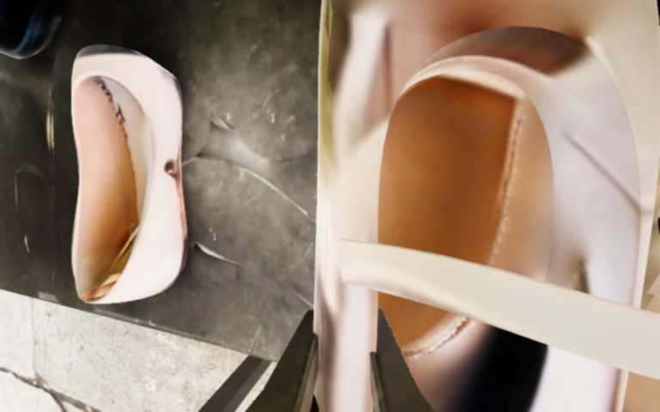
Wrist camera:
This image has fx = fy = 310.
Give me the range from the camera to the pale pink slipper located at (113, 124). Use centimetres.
about 26.2 centimeters

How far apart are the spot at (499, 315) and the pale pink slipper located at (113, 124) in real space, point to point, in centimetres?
about 31.3 centimeters

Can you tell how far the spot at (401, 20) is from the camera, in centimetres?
about 7.6 centimeters

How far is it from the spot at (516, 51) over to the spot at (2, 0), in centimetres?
about 35.3 centimeters

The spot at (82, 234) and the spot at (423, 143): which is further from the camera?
the spot at (82, 234)

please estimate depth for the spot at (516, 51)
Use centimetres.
about 8.8 centimeters

